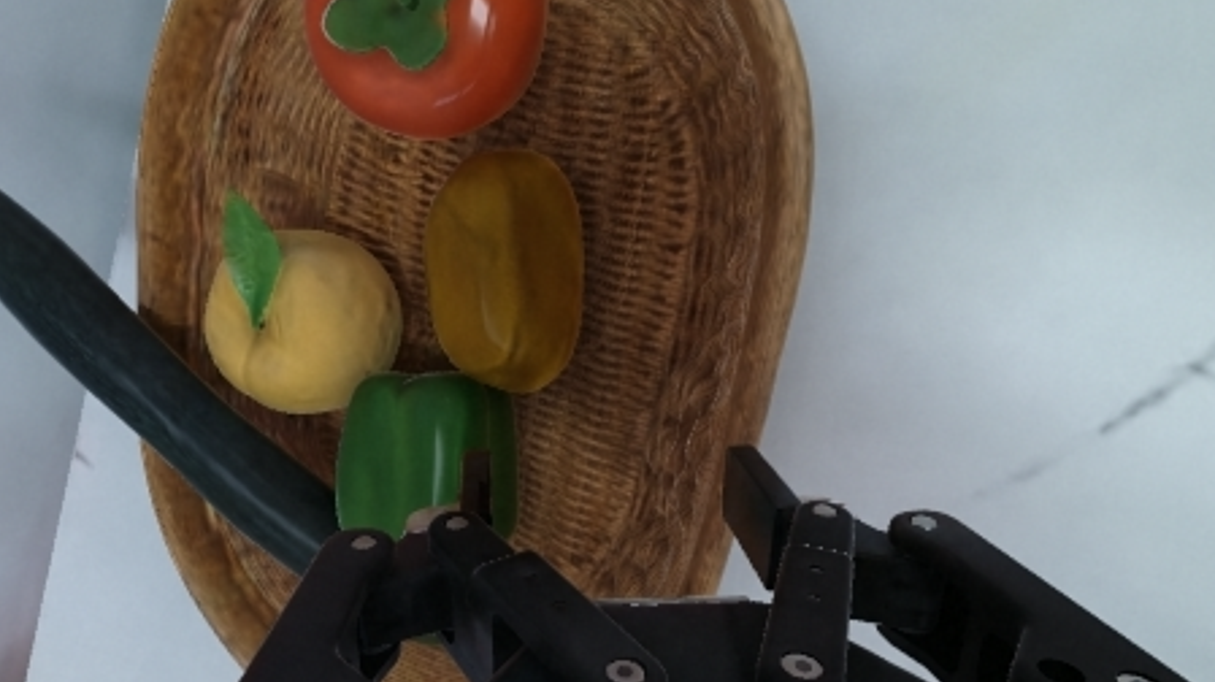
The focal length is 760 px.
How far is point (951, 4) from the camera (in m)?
0.251
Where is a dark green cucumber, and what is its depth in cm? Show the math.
Position in the image: (82, 326)
Endpoints: (49, 354), (110, 287)
Size in the image = √((110 - 49)² + (354 - 287)²) = 91 px
True size ≈ 3.5 cm
Depth = focal length × true size / size in the image = 760 × 3.5 / 91 = 29.2 cm
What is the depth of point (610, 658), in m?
0.109
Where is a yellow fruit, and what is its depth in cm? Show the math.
Position in the image: (288, 288)
Endpoints: (214, 281), (394, 361)
Size in the image = √((394 - 214)² + (361 - 281)²) = 197 px
True size ≈ 8.0 cm
Depth = focal length × true size / size in the image = 760 × 8.0 / 197 = 30.9 cm
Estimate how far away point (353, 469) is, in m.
0.299
